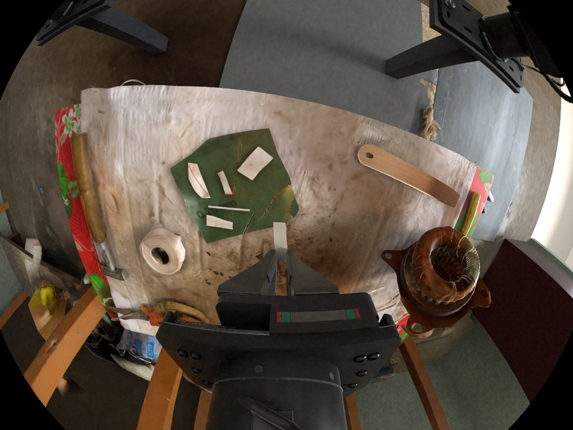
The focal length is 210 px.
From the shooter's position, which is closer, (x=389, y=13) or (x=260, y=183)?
(x=260, y=183)

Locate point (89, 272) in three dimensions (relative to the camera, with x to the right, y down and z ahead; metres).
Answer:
(-0.371, 0.108, 0.267)

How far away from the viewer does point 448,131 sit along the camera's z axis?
478 millimetres

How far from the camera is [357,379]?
0.08m

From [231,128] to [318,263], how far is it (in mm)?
182

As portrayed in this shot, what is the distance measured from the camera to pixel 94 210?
0.20 m

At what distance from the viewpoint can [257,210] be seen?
21.9cm

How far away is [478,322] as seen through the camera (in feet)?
2.36

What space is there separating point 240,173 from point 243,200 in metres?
0.03

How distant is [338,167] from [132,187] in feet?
0.77

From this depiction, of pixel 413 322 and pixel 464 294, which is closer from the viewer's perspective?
pixel 464 294

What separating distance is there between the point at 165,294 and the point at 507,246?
1.34 m

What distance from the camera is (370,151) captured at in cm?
19.6

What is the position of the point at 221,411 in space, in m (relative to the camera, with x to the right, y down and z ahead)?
(-0.022, 0.067, 0.048)

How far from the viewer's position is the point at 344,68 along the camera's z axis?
1.379 ft

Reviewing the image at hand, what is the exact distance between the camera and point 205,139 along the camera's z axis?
19.0 centimetres

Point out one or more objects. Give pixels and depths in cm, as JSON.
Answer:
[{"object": "flat brown strip", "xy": [399, 173], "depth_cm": 20.5}, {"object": "white tape roll", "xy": [158, 246], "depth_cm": 21.8}, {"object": "hammer", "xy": [84, 176], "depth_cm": 17.7}, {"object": "green sandpaper sheet", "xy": [273, 201], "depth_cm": 21.6}, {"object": "paper offcut", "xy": [194, 178], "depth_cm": 20.0}, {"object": "brown motor stator", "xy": [432, 288], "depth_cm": 16.2}]
